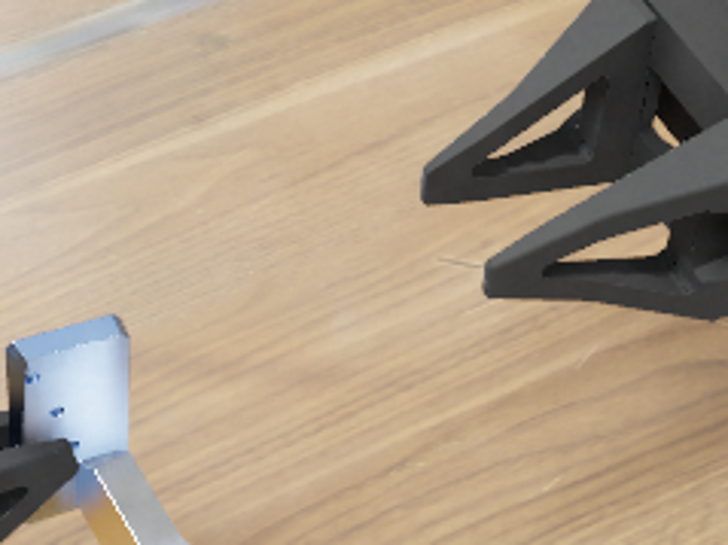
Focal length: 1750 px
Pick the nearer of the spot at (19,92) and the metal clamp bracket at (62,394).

the metal clamp bracket at (62,394)

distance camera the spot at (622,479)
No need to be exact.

66 centimeters

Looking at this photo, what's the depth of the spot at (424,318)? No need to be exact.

71 centimeters

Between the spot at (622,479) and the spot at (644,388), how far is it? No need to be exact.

4 centimeters

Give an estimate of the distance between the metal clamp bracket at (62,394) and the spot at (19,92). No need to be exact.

34 centimeters

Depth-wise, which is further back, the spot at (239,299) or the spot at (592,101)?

the spot at (239,299)

